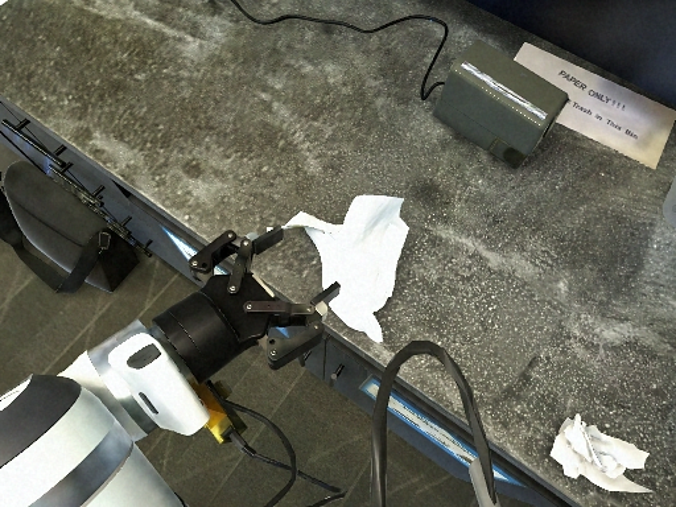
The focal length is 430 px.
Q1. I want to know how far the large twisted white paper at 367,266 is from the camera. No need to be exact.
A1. Roughly 0.54 metres

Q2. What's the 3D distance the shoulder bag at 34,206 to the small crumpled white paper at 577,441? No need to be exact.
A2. Roughly 1.44 metres

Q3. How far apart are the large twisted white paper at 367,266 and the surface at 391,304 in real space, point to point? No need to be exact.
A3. Roughly 0.07 metres

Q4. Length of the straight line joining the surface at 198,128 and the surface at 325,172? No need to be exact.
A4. Roughly 0.21 metres

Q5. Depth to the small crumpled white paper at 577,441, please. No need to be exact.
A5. Roughly 0.47 metres

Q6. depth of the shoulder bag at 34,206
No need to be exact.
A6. Roughly 1.27 metres

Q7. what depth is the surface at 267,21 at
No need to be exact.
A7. Roughly 0.74 metres

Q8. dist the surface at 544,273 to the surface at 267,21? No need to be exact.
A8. Roughly 0.60 metres

